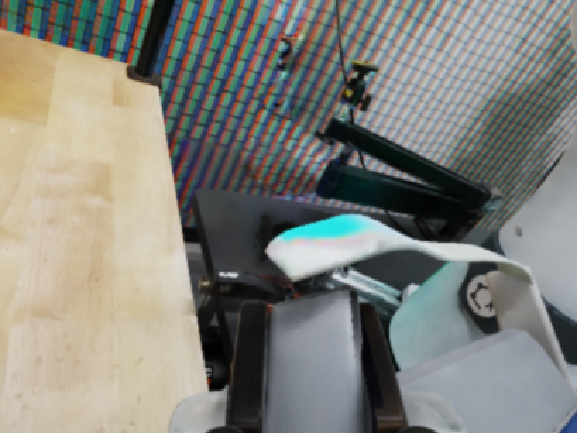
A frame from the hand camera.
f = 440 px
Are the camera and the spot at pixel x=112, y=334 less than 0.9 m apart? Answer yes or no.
Yes
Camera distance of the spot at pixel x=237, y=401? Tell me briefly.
Close to 0.094 m.
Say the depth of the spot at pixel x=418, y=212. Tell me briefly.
Estimated at 0.636 m.
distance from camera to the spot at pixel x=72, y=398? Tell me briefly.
About 0.318 m from the camera.
